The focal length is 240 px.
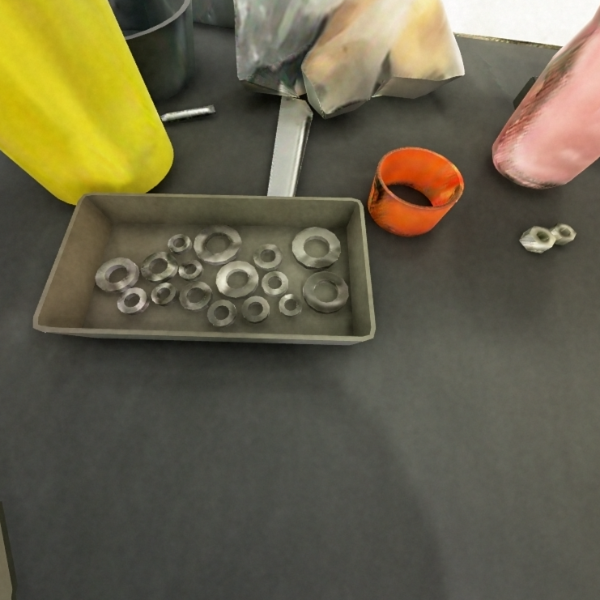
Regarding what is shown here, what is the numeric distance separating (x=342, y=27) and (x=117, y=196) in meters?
0.188

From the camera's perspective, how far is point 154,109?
14.4 centimetres

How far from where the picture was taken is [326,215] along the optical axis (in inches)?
5.41

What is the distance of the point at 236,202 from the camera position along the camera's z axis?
12.9 cm

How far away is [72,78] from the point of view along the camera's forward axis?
99 mm

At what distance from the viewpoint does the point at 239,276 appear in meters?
0.129

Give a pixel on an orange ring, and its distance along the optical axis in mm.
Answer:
(405, 168), 162 mm

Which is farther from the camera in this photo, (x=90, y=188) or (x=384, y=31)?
(x=384, y=31)

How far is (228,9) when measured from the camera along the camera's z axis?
0.776 ft

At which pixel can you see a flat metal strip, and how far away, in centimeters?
[291,141], 18.1 centimeters

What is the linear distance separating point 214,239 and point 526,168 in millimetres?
211

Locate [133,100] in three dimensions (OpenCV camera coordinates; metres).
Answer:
(-0.086, -0.103, 0.123)

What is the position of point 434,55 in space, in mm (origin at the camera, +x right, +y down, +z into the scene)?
(100, -182, 178)

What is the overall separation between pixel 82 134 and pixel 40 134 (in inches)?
0.61

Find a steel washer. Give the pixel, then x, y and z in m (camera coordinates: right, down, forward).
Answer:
[245, 304], at (-0.027, 0.002, 0.119)

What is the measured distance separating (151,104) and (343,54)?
0.431 feet

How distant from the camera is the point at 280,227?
0.469 ft

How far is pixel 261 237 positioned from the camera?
140 mm

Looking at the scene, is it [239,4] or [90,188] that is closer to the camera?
[90,188]

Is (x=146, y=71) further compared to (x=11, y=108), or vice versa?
(x=146, y=71)
